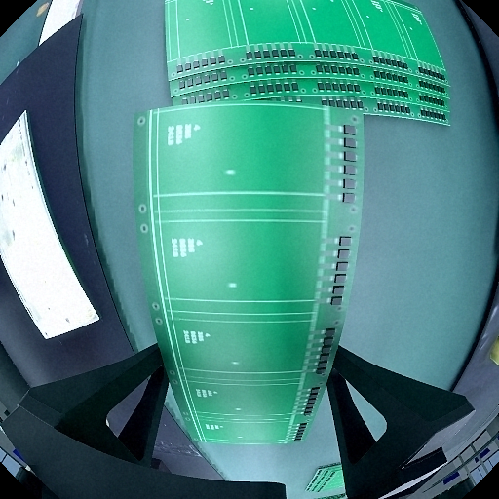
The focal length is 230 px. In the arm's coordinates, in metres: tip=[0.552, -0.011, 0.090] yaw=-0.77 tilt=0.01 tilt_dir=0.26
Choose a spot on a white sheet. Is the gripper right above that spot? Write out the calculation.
White sheet: at (56, 290)
Where the gripper would land: (248, 309)
Error right in the picture ~ -0.158 m
Error up in the picture ~ 0.008 m
Picture right, in the arm's axes = (cos(yaw), sin(yaw)) = (cos(-0.77), sin(-0.77)) = (0.718, -0.696)
Picture up, in the arm's axes = (-sin(yaw), cos(yaw)) = (0.696, 0.718)
Move = error right * picture right + error up * picture up = -0.158 * (0.718, -0.696) + 0.008 * (0.696, 0.718) = (-0.108, 0.116) m
New position = tip + move = (0.552, -0.011) + (-0.108, 0.116) = (0.444, 0.105) m
Length of the move = sqrt((-0.108)**2 + 0.116**2) = 0.158 m
Lined up (within 0.02 m)? 0.158 >= 0.02, so no
